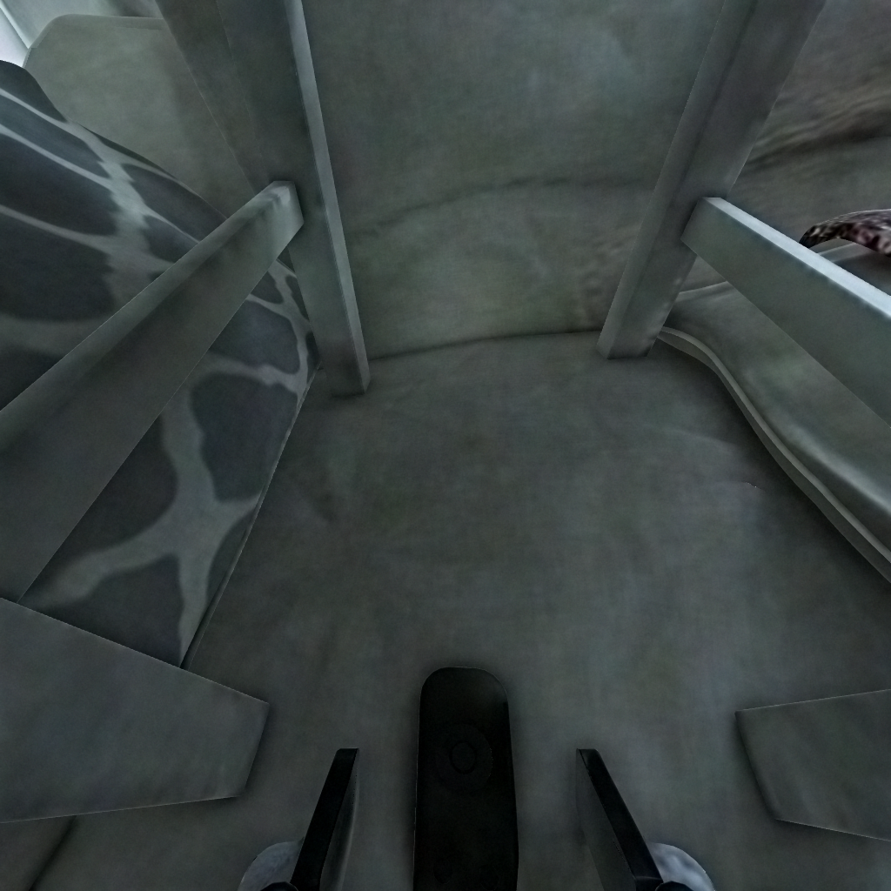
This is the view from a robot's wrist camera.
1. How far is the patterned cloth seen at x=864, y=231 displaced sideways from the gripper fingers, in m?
right by 0.214 meters
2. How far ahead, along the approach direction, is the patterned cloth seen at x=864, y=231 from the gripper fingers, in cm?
7.0 centimeters
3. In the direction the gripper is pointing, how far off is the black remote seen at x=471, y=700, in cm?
1.4 centimeters
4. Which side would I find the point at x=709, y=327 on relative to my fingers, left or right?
right
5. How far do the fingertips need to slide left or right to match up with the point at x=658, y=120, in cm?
right by 13.5 centimeters
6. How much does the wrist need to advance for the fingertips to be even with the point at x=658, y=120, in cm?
12.3 centimeters
